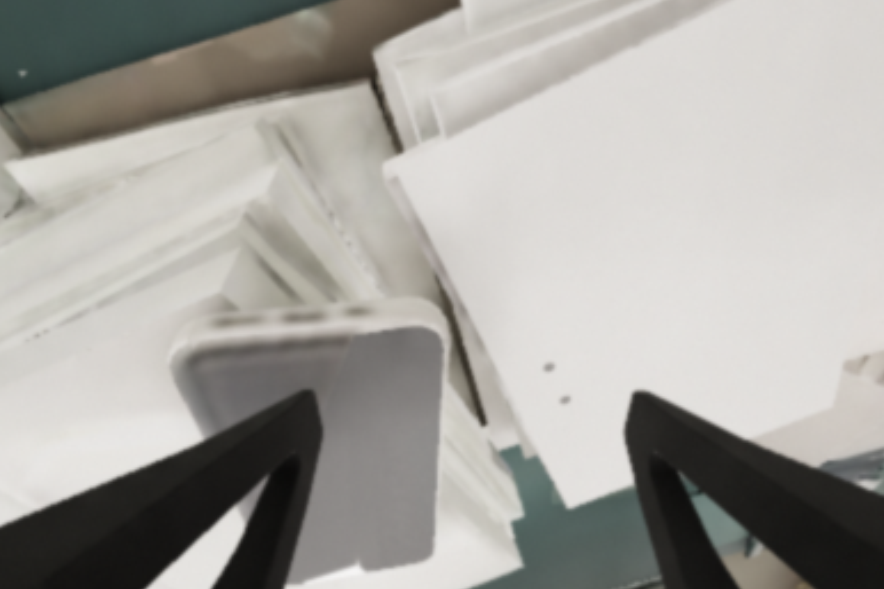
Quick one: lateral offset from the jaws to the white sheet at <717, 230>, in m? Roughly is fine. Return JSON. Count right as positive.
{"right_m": 0.10}

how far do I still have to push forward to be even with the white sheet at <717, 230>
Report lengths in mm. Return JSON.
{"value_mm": 84}

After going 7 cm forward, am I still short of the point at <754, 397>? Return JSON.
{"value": true}

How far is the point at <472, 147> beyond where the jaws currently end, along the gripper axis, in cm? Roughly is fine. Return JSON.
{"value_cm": 6}

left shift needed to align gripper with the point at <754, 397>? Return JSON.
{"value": false}

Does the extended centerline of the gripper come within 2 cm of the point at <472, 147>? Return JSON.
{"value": false}

